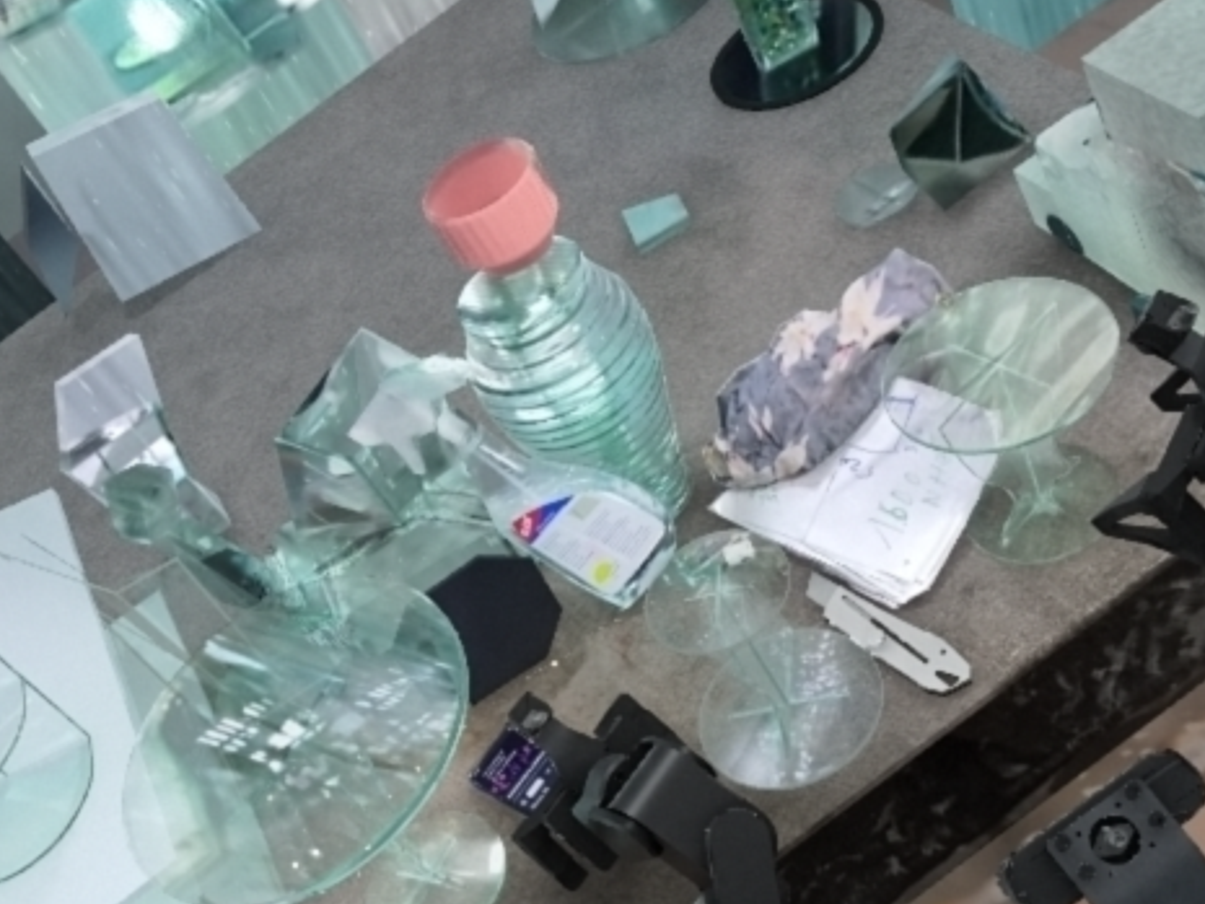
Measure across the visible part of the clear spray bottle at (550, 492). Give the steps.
True span ≈ 8.6 cm
Edges: (517, 546), (569, 463)
Span in pixels = sqrt((569 - 517)^2 + (546 - 463)^2) = 98 px
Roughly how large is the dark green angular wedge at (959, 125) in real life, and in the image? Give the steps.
True span ≈ 11.1 cm
Edges: (907, 173), (994, 94)
Span in pixels = sqrt((994 - 907)^2 + (173 - 94)^2) = 118 px
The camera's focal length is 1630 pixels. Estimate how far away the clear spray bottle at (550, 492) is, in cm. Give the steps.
Depth = focal length * true span / span in pixels = 1630 * 8.6 / 98 = 143.0 cm
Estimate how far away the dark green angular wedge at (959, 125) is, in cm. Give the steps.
Depth = focal length * true span / span in pixels = 1630 * 11.1 / 118 = 153.3 cm
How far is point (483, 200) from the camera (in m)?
1.372
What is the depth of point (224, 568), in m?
1.469
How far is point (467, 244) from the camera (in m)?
1.304
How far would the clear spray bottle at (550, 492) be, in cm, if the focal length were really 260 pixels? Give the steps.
Depth = focal length * true span / span in pixels = 260 * 8.6 / 98 = 22.8 cm
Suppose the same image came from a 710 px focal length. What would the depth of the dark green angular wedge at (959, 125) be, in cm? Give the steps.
Depth = focal length * true span / span in pixels = 710 * 11.1 / 118 = 66.8 cm
